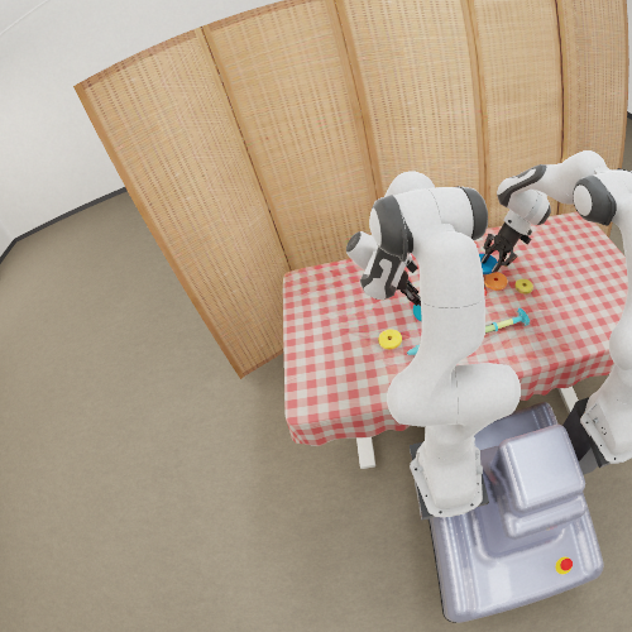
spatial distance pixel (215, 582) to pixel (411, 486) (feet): 3
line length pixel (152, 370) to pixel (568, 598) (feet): 9
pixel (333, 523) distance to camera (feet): 5
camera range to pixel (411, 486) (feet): 5
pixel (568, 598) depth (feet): 3
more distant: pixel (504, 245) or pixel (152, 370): pixel (152, 370)
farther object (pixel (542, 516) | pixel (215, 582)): pixel (215, 582)
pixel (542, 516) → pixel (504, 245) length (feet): 3
